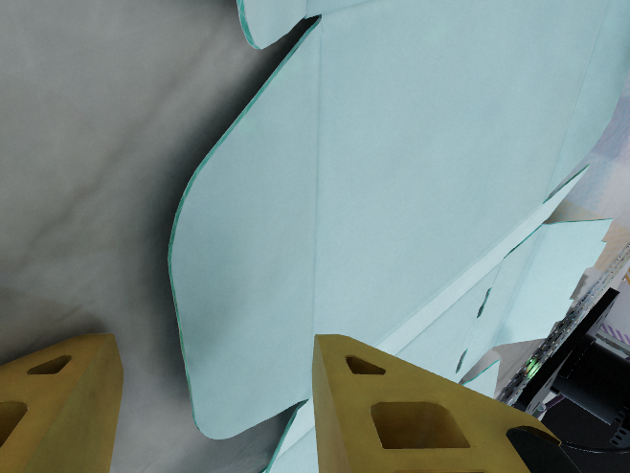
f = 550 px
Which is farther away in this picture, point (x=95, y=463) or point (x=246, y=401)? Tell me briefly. Probably point (x=246, y=401).
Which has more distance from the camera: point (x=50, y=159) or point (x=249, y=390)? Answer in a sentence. Point (x=249, y=390) is the more distant one.
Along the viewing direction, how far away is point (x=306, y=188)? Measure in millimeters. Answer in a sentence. It's roughly 109 millimeters from the lens.
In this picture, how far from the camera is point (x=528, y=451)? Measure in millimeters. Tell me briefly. Maybe 66 millimeters.
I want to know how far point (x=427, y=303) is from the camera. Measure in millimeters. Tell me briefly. 187 millimeters from the camera.
